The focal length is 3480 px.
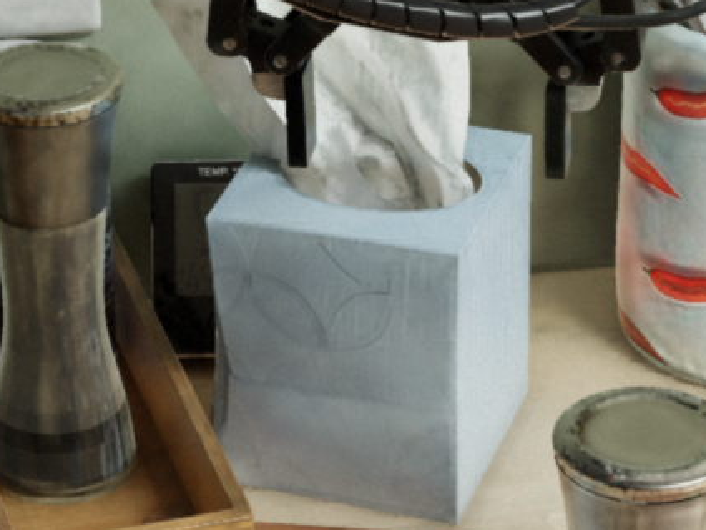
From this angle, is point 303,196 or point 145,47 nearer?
point 303,196

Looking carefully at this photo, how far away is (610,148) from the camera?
1.655 metres

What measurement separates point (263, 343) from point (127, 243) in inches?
7.27

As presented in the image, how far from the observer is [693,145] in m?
1.518

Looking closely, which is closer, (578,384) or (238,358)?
(238,358)

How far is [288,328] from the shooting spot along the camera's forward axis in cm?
146.3

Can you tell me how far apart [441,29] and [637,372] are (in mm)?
614

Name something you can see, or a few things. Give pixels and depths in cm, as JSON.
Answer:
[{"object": "blue tissue box", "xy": [414, 377], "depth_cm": 145.5}, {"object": "tall pepper grinder", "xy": [55, 299], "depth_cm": 144.7}]

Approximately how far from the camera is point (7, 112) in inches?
54.84

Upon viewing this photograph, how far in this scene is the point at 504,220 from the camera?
148.6 cm

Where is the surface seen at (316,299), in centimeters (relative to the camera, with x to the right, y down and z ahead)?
(-1.5, 1.5, 145.1)

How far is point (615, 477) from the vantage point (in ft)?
3.862

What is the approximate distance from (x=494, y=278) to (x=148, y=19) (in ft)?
0.705

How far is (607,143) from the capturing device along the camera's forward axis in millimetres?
1654

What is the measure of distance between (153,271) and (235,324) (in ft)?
0.436

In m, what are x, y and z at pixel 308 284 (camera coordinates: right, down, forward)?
(-0.019, 0.008, 1.449)

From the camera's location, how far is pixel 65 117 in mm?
1394

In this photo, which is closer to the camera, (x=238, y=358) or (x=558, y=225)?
(x=238, y=358)
